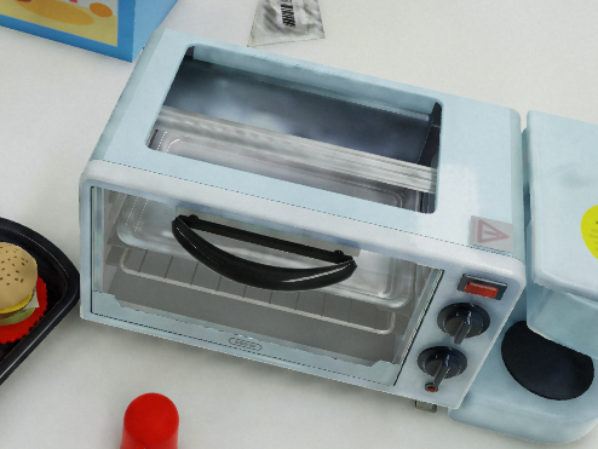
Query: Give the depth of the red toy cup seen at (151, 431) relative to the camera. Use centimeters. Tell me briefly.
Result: Roughly 65.1 centimetres.
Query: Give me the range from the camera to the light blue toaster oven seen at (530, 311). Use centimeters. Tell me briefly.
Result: The light blue toaster oven seen at (530, 311) sits about 64.9 centimetres away.
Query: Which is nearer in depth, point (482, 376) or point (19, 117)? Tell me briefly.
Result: Point (482, 376) is closest.
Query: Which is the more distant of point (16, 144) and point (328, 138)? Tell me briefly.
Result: Point (16, 144) is the more distant one.
